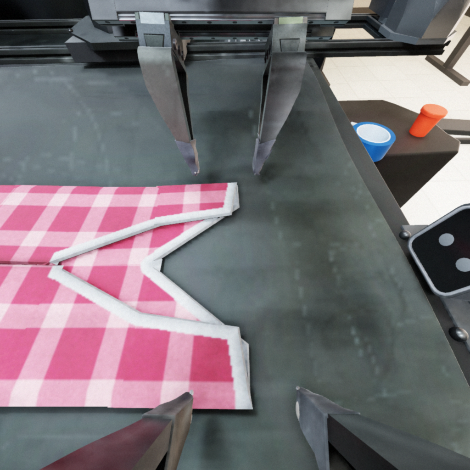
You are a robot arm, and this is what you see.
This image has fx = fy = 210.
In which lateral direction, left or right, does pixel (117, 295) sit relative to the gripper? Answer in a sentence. The answer is left.
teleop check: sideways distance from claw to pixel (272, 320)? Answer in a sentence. My estimate is 2.0 centimetres to the right.
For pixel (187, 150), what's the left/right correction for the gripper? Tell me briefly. Best guess: 4.1 centimetres to the left.
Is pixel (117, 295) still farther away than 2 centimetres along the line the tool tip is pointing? Yep.
